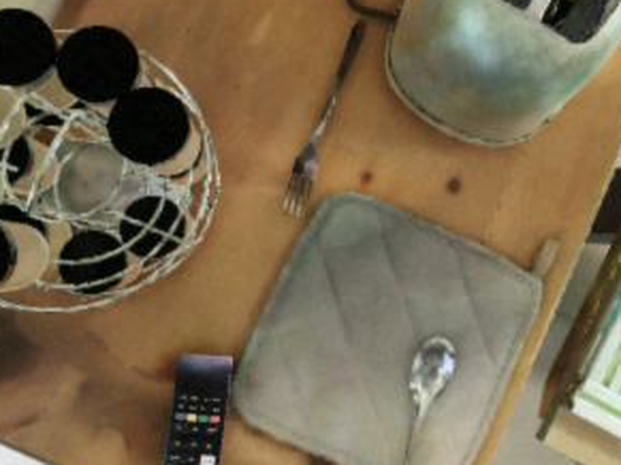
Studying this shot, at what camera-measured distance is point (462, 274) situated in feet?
2.328

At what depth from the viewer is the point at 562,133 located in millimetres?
721

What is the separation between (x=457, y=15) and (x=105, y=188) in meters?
0.331

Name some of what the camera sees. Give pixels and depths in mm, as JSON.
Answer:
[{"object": "spice rack", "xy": [97, 167], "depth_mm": 711}, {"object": "grey quilted mat", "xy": [434, 278], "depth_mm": 709}, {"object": "silver spoon", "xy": [438, 355], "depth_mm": 702}]

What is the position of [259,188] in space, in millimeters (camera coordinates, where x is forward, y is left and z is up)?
(720, 41, 39)

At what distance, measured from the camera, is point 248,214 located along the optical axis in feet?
2.360

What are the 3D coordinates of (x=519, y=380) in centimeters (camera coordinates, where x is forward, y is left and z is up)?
(71.8, -18.2, -12.8)

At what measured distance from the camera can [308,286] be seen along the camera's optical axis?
2.320 feet

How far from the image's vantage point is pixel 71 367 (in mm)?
718

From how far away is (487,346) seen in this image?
0.709 meters

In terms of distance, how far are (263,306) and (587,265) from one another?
3.523 feet

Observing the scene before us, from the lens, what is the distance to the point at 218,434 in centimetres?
69.0

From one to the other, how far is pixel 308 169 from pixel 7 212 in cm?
23.5

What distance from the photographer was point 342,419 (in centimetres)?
70.5
